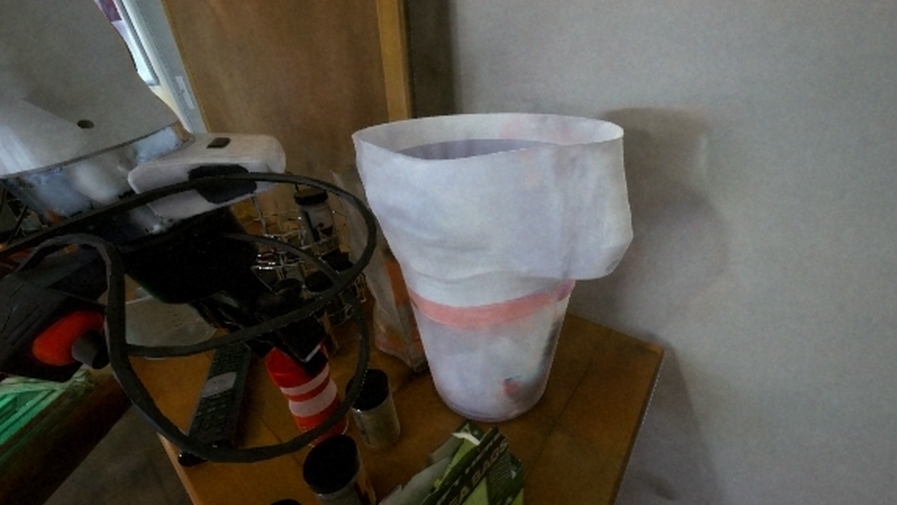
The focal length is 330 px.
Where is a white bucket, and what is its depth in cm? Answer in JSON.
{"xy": [525, 352], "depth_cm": 33.5}
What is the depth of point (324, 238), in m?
0.490
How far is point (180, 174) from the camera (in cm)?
18.9
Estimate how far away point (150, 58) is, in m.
1.367
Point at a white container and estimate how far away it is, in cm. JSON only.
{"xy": [539, 205], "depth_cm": 22.3}
